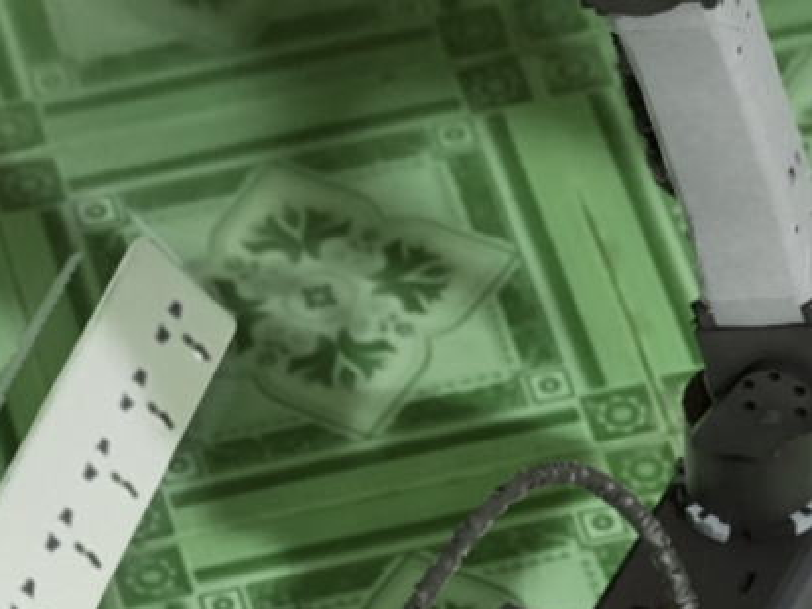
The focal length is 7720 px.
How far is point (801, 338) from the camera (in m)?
3.434
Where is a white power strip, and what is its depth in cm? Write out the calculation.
Pixel: (115, 391)
Edges: (11, 463), (133, 531)
Span in the image = √((133 - 11)² + (531 - 463)²) = 140 px
True span ≈ 7.2 cm
Distance = focal length × true span / span in the image = 7720 × 7.2 / 140 = 397.0 cm
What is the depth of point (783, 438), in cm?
347.2
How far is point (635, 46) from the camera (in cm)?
333.9
